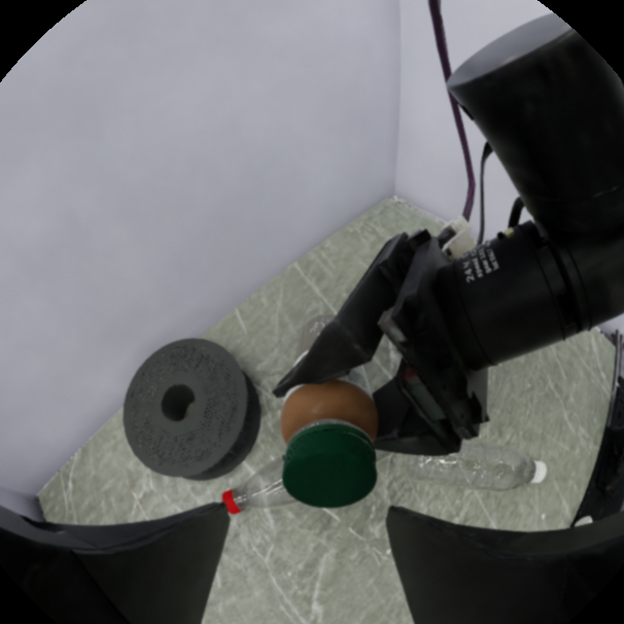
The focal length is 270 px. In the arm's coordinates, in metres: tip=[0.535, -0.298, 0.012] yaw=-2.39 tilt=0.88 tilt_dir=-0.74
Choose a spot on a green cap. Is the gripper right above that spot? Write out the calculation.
Green cap: pixel (324, 466)
Going straight down, the gripper lands at: (314, 503)
Gap right in the image ≈ 0.006 m
Gap up in the image ≈ 0.016 m
Image right, in the arm's axes = (cos(yaw), sin(yaw)) = (cos(-2.39), sin(-2.39)) = (-0.731, -0.683)
Image up, in the arm's axes = (-sin(yaw), cos(yaw)) = (0.683, -0.731)
Move = gap right × image right + gap up × image up = 0.006 × (-0.731, -0.683) + 0.016 × (0.683, -0.731) = (0.007, -0.016) m
New position = tip + move = (0.535, -0.298) + (0.007, -0.016) = (0.542, -0.314) m
Distance to move = √(0.007² + (-0.016)²) = 0.017 m
Lined up (within 0.02 m)? 0.017 < 0.02, so yes
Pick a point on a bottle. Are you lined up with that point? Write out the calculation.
Bottle: pixel (349, 394)
Going straight down, the gripper lands at: (314, 503)
Gap right in the image ≈ 0.017 m
Gap up in the image ≈ 0.050 m
Image right, in the arm's axes = (cos(yaw), sin(yaw)) = (cos(-2.39), sin(-2.39)) = (-0.731, -0.683)
Image up, in the arm's axes = (-sin(yaw), cos(yaw)) = (0.683, -0.731)
Move = gap right × image right + gap up × image up = 0.017 × (-0.731, -0.683) + 0.050 × (0.683, -0.731) = (0.022, -0.048) m
New position = tip + move = (0.535, -0.298) + (0.022, -0.048) = (0.557, -0.346) m
Distance to move = √(0.022² + (-0.048)²) = 0.053 m
Lined up (within 0.02 m)? 0.053 ≥ 0.02, so no
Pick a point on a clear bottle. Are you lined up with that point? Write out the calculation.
Clear bottle: pixel (499, 474)
Going straight down, the gripper lands at: (314, 503)
Gap right in the image ≈ 0.204 m
Gap up in the image ≈ -0.009 m, ignoring height (the point only appears above the landing spot because of the viewpoint)
Image right, in the arm's axes = (cos(yaw), sin(yaw)) = (cos(-2.39), sin(-2.39)) = (-0.731, -0.683)
Image up, in the arm's axes = (-sin(yaw), cos(yaw)) = (0.683, -0.731)
Move = gap right × image right + gap up × image up = 0.204 × (-0.731, -0.683) + (-0.009) × (0.683, -0.731) = (-0.155, -0.133) m
New position = tip + move = (0.535, -0.298) + (-0.155, -0.133) = (0.380, -0.431) m
Distance to move = √((-0.155)² + (-0.133)²) = 0.204 m
Lined up (within 0.02 m)? 0.204 ≥ 0.02, so no
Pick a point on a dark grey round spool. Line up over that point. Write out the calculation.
Dark grey round spool: pixel (208, 386)
Going straight down, the gripper lands at: (314, 503)
Gap right in the image ≈ -0.154 m
Gap up in the image ≈ 0.126 m
Image right, in the arm's axes = (cos(yaw), sin(yaw)) = (cos(-2.39), sin(-2.39)) = (-0.731, -0.683)
Image up, in the arm's axes = (-sin(yaw), cos(yaw)) = (0.683, -0.731)
Move = gap right × image right + gap up × image up = -0.154 × (-0.731, -0.683) + 0.126 × (0.683, -0.731) = (0.199, 0.013) m
New position = tip + move = (0.535, -0.298) + (0.199, 0.013) = (0.734, -0.285) m
Distance to move = √(0.199² + 0.013²) = 0.199 m
Lined up before moving (within 0.02 m)? 0.199 ≥ 0.02, so no
